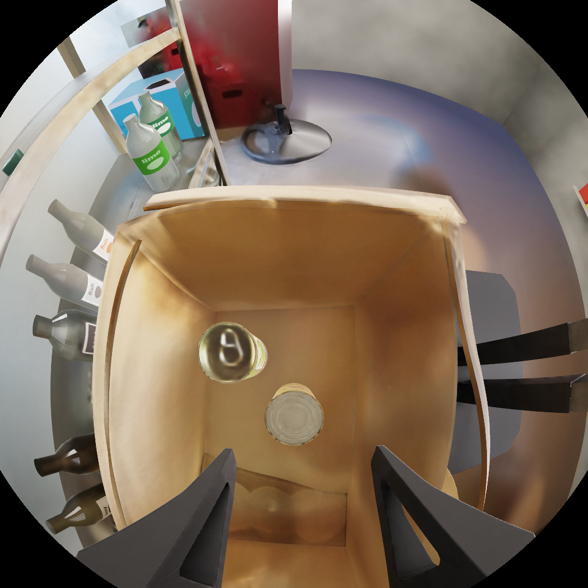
spatial distance the lime drink bottle seen at (158, 169) to pixel (488, 279) (mm)	936
the small bottle seen at (88, 296) range from camera (mm)	285
the lime drink bottle seen at (158, 169) distance from lens (mm)	366
the can seen at (290, 417) camera range (mm)	197
camera depth of the dark bottle seen at (81, 453) (mm)	169
pixel (390, 232) camera range (mm)	138
pixel (488, 279) depth (from camera) (mm)	576
depth of pixel (97, 317) (mm)	102
